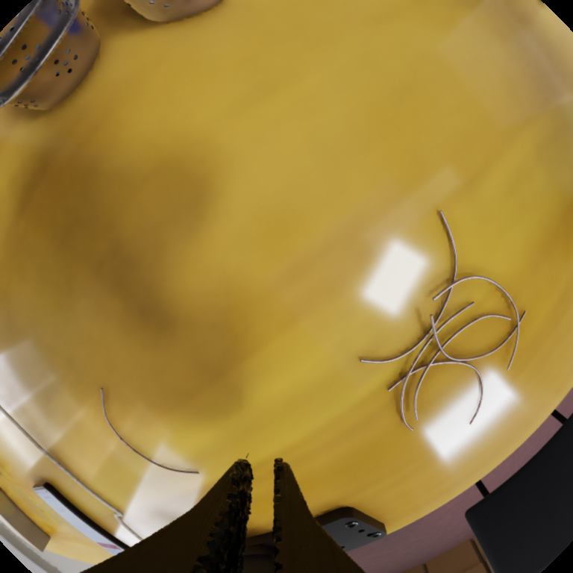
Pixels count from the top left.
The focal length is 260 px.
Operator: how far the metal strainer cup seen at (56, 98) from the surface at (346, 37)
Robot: Approximately 6.1 inches
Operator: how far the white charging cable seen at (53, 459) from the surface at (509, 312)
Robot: Approximately 14.4 inches
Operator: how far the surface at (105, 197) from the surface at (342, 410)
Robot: Approximately 6.1 inches
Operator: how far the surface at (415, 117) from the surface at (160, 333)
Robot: Approximately 6.0 inches
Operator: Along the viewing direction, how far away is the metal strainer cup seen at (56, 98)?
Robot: Approximately 3.0 inches
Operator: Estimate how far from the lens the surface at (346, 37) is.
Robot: Approximately 3.3 inches
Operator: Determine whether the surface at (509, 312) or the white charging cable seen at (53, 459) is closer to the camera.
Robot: The surface at (509, 312)
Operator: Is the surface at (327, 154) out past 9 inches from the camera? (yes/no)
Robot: No
